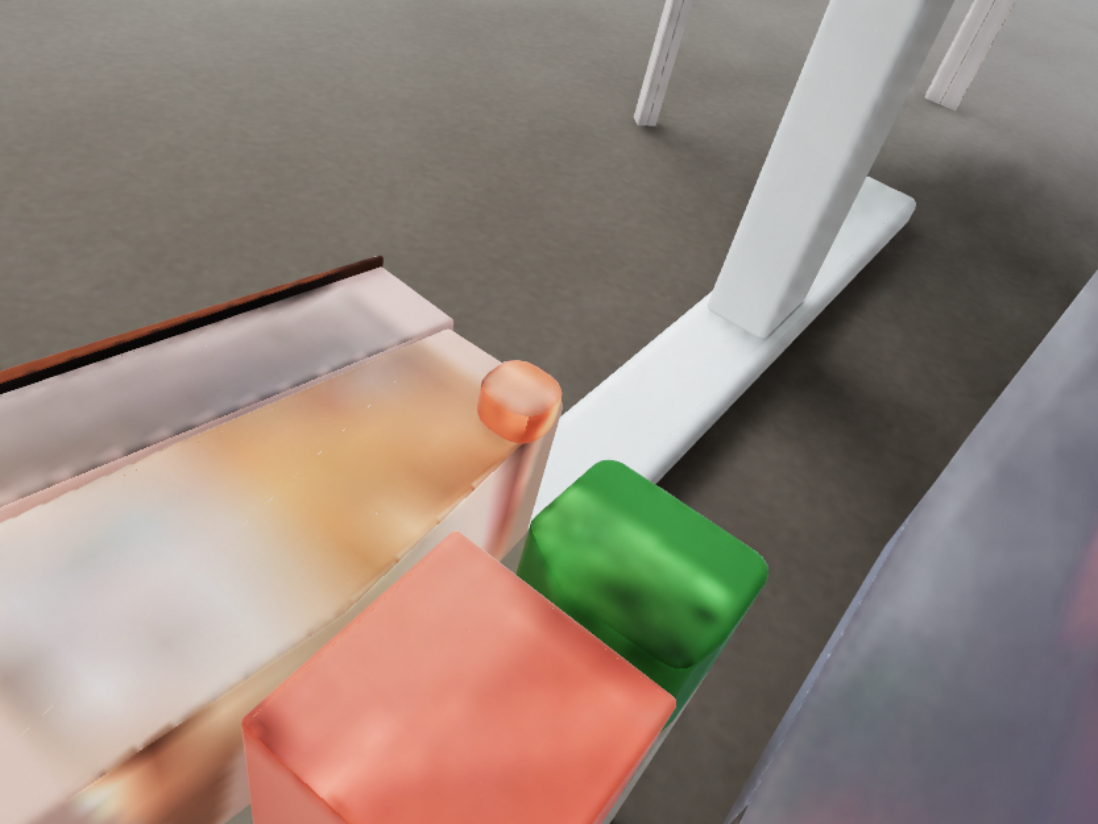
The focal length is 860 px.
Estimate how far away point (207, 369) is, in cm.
26.0
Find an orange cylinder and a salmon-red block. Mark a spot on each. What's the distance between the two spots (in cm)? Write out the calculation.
Orange cylinder: at (513, 406), depth ~ 25.2 cm
Salmon-red block: at (522, 706), depth ~ 20.2 cm
Offset across the image ~ 7.1 cm
Depth offset = 25.2 - 20.2 = 5.0 cm
Straight-line distance = sqrt(offset across the image**2 + depth offset**2) = sqrt(7.1**2 + 5.0**2) = 8.7 cm
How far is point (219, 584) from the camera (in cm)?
21.0
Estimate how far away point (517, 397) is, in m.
0.254
